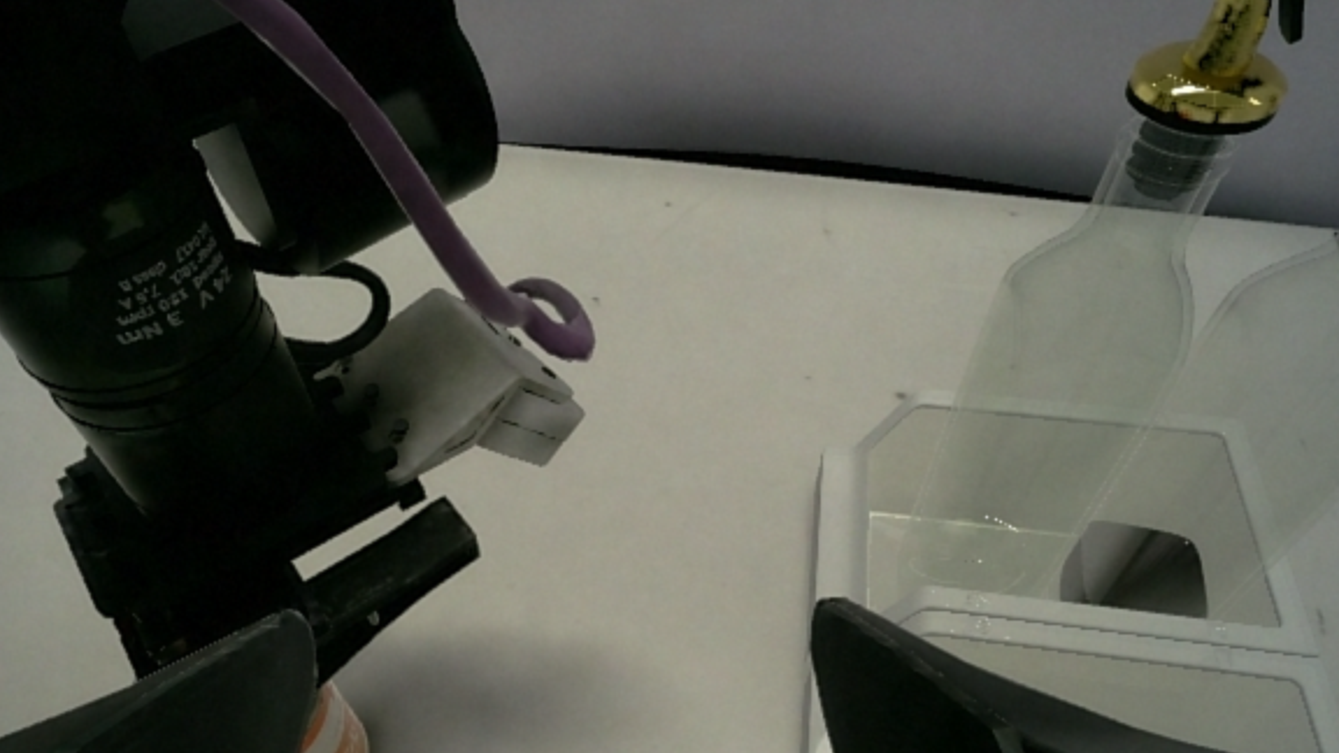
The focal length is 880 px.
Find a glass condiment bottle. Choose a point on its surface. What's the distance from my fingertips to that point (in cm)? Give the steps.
Where the fingertips would meet: at (565, 588), depth ≈ 14.2 cm
Glass condiment bottle: at (1107, 284), depth ≈ 26.4 cm
Forward = object depth - fingertip depth = 26.4 - 14.2 = 12.2 cm
Right of the fingertips ≈ 15.5 cm
Down from the fingertips ≈ -7.7 cm
Total distance = √(forward² + right² + down²) = √(12.2² + 15.5² + (-7.7)²) = 21.2 cm
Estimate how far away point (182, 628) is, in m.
0.239
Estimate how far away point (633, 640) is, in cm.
43.4
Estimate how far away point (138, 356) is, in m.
0.198
